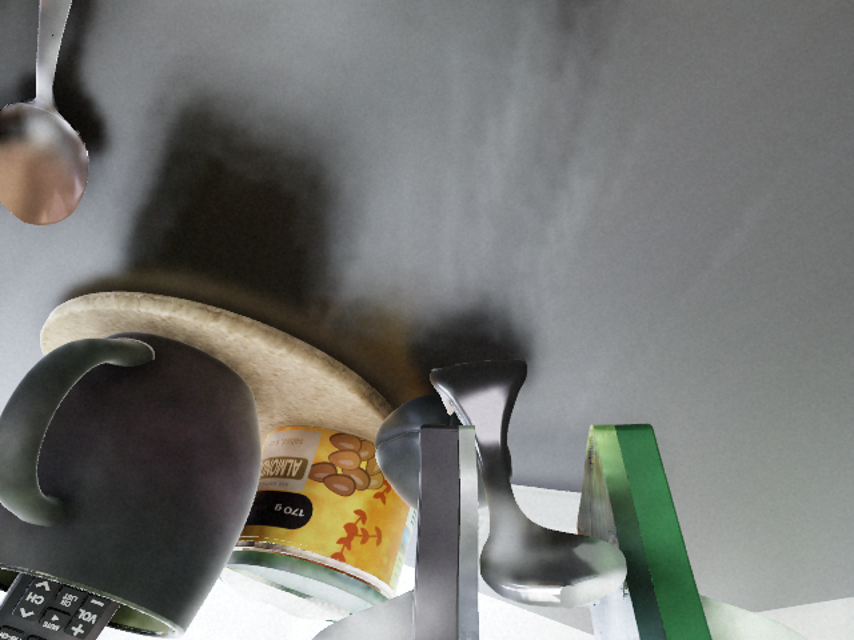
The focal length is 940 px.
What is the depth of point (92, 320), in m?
0.408
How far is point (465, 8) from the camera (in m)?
0.221
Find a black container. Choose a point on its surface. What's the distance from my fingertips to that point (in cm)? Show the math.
Where the fingertips would meet: at (528, 475), depth ≈ 12.2 cm
Black container: at (116, 416), depth ≈ 36.1 cm
Forward = object depth - fingertip depth = 36.1 - 12.2 = 23.9 cm
Right of the fingertips ≈ -13.2 cm
Down from the fingertips ≈ 1.7 cm
Distance = √(forward² + right² + down²) = √(23.9² + (-13.2)² + 1.7²) = 27.4 cm
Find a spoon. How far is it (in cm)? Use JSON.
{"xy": [42, 166], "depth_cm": 31.9}
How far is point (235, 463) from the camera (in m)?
0.384
